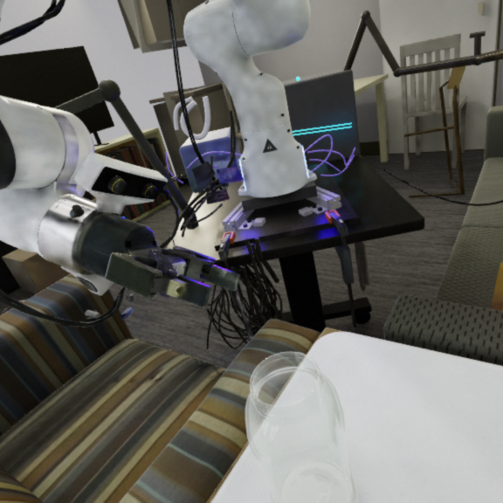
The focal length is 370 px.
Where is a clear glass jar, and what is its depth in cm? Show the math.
Pixel: (277, 421)
Edges: (248, 438), (345, 423)
Apparent size = √((345 - 248)² + (438 - 423)²) = 98 px
Physical size ≈ 7.7 cm
Distance = focal length · physical size / apparent size = 370 · 7.7 / 98 = 29.1 cm
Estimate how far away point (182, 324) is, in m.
1.855
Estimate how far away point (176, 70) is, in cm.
75.0
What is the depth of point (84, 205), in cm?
42.7
